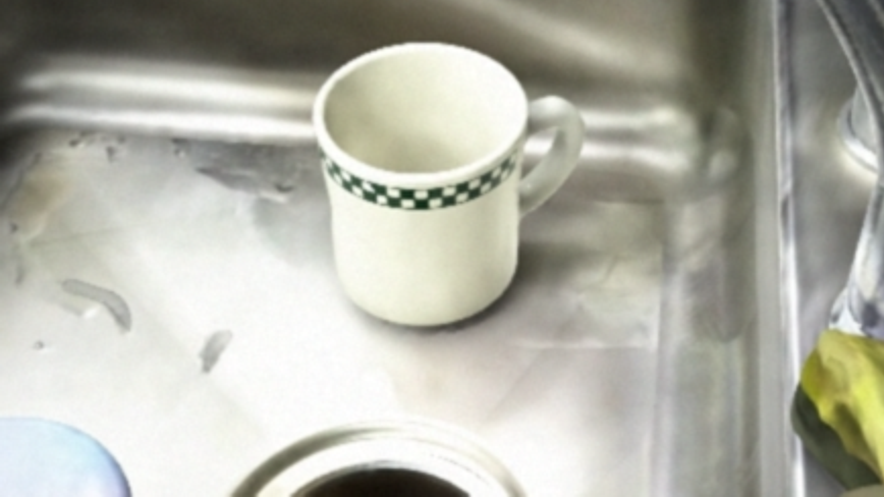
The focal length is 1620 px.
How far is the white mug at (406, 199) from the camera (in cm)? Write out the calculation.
Physical size: about 11.1 cm
Edges: (352, 299), (486, 57)
Apparent size = sqrt((486 - 352)^2 + (299 - 57)^2) = 277 px
Depth = focal length * physical size / apparent size = 1620 * 11.1 / 277 = 64.9 cm
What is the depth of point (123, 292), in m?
0.654
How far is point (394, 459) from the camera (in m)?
0.612
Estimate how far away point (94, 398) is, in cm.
61.3
